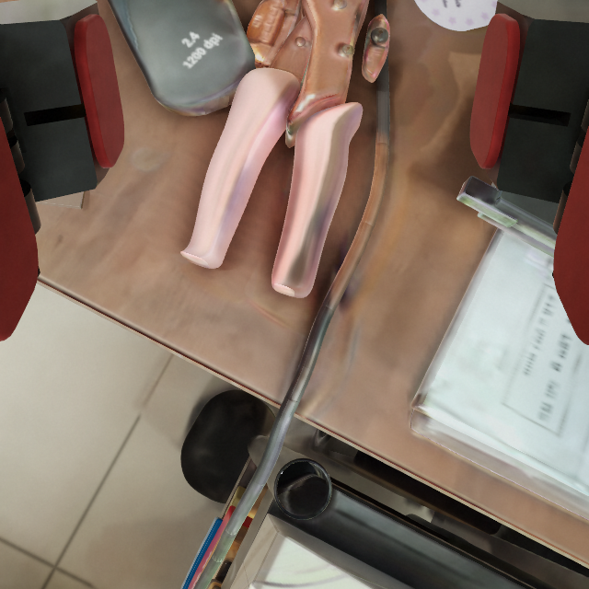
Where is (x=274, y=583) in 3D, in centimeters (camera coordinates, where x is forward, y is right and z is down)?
(32.5, -1.2, 17.0)

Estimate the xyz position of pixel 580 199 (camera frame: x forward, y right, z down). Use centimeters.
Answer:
(8.6, 4.4, -1.5)

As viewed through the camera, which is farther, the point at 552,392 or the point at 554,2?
the point at 552,392

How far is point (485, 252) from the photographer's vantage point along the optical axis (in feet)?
0.913

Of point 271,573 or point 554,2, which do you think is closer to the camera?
point 554,2

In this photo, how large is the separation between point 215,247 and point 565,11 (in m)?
0.161

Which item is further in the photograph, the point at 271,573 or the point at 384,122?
the point at 271,573

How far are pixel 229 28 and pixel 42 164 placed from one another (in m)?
0.179

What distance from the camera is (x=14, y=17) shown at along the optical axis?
12.0 cm

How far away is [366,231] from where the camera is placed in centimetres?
27.0

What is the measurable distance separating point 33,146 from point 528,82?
0.111 metres

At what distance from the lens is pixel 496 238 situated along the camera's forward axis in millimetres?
277

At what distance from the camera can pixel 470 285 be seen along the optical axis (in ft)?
0.893

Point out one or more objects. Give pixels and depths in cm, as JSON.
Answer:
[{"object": "cable", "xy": [324, 321], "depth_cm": 25.6}]

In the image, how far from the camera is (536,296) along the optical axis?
0.272 metres

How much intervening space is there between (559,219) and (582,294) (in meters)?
0.042

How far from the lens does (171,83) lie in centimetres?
26.7

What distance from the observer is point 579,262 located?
0.084 metres
